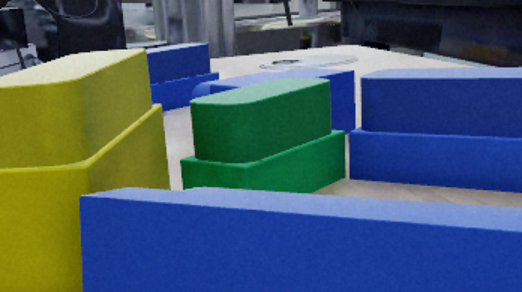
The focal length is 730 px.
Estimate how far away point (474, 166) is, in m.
0.259
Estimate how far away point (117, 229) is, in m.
0.164
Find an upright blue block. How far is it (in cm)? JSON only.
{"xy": [485, 129], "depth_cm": 25.4}
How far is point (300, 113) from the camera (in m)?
0.264
